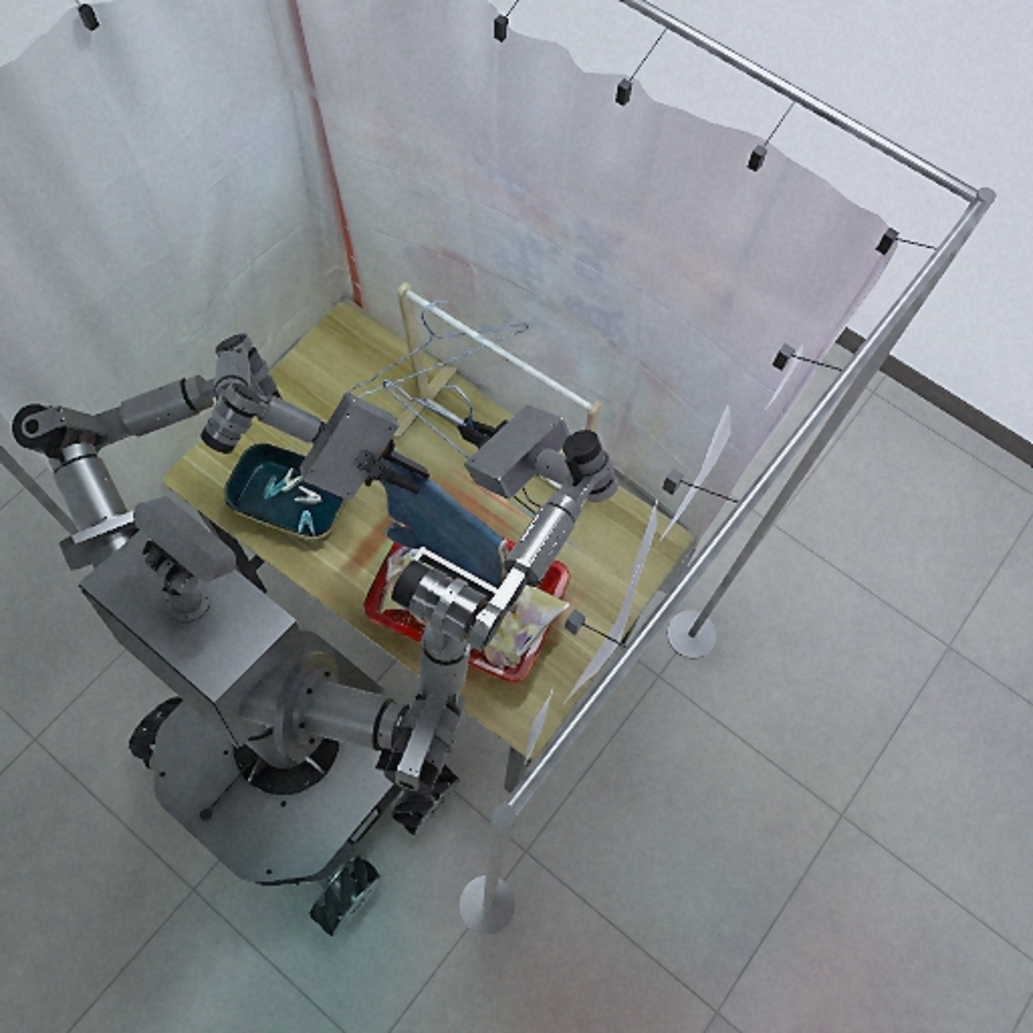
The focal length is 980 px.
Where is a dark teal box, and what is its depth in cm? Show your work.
Position in the image: (257, 469)
Endpoints: (232, 470), (341, 512)
Span in pixels = √((341 - 232)² + (512 - 470)²) = 117 px
Actual span ≈ 25.6 cm
Depth = focal length × actual span / span in pixels = 980 × 25.6 / 117 = 214.4 cm
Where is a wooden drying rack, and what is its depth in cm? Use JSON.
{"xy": [408, 307], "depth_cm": 186.1}
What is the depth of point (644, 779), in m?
2.64
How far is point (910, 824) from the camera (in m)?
2.62
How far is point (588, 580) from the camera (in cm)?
207.8
